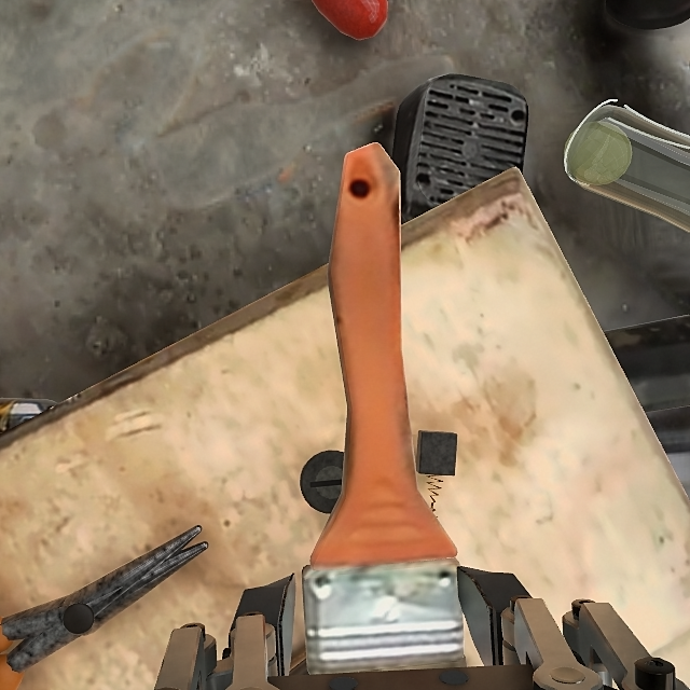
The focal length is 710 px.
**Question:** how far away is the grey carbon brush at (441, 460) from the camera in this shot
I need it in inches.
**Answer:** 10.6 in

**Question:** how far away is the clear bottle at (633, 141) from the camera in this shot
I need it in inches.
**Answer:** 16.0 in

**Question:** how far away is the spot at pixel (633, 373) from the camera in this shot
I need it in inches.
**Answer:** 13.9 in

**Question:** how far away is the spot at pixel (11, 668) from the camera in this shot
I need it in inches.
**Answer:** 9.9 in

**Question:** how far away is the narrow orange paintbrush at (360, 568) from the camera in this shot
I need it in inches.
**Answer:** 8.5 in

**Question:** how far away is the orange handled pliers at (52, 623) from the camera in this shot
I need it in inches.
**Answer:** 9.9 in

